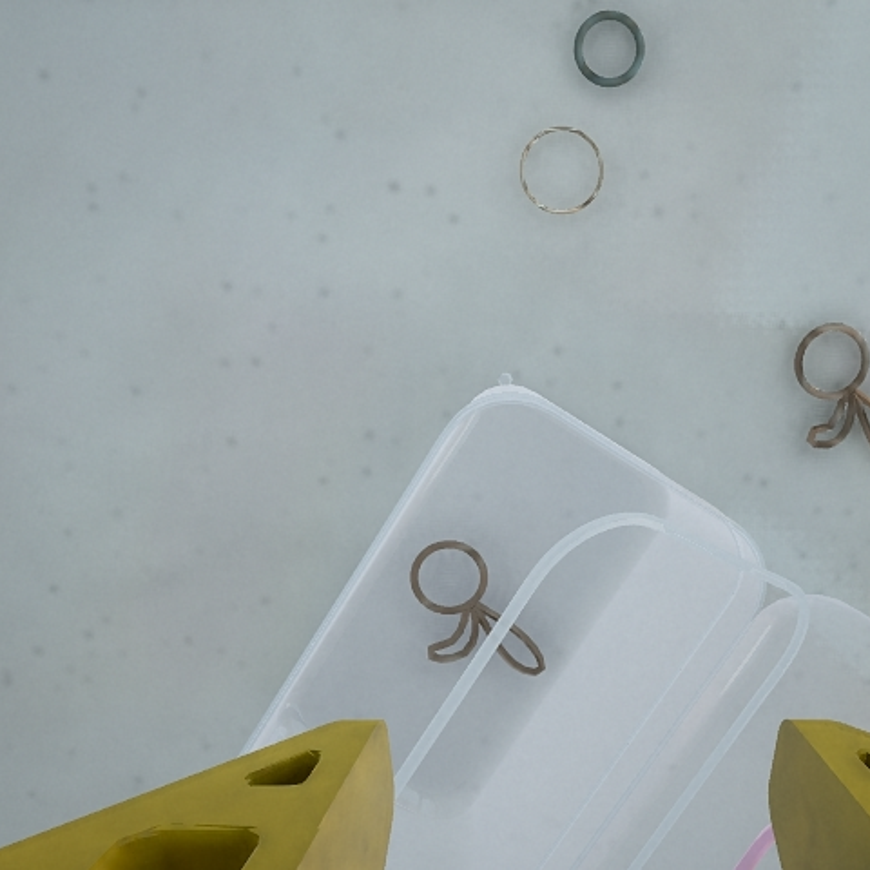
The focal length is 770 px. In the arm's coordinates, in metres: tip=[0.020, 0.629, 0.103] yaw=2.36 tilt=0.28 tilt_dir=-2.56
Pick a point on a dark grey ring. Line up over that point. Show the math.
Dark grey ring: pixel (599, 19)
Spot straight below the gripper: (532, 487)
Error right in the picture ≈ 0.015 m
Error up in the picture ≈ 0.114 m
Picture right, in the arm's axes = (cos(yaw), sin(yaw)) = (cos(2.36), sin(2.36)) = (-0.710, 0.704)
Picture up, in the arm's axes = (-sin(yaw), cos(yaw)) = (-0.704, -0.710)
Move = error right * picture right + error up * picture up = 0.015 * (-0.710, 0.704) + 0.114 * (-0.704, -0.710) = (-0.091, -0.070) m
Goal = tip + move = (0.020, 0.629) + (-0.091, -0.070) = (-0.071, 0.559) m
Length of the move = sqrt((-0.091)^2 + (-0.070)^2) = 0.115 m
Lined up before moving (within 0.02 m)? 0.115 >= 0.02, so no
